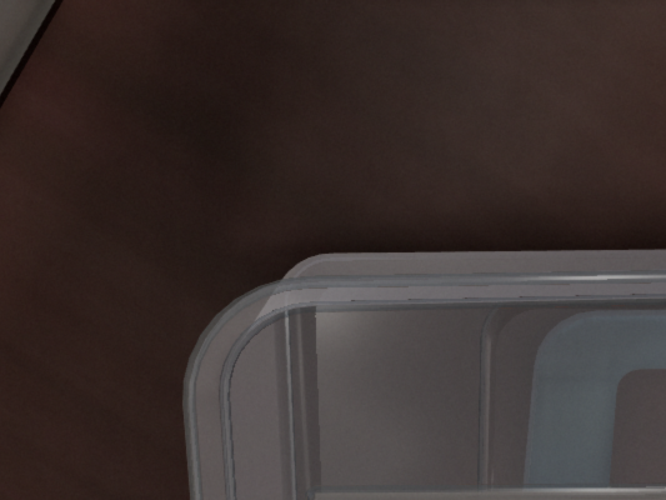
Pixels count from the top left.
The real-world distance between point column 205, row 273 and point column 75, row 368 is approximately 4.0 centimeters.
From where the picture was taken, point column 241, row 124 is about 20.8 centimeters away.
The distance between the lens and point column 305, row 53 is 20.3 centimeters.
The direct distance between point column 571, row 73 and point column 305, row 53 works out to 5.8 centimeters.
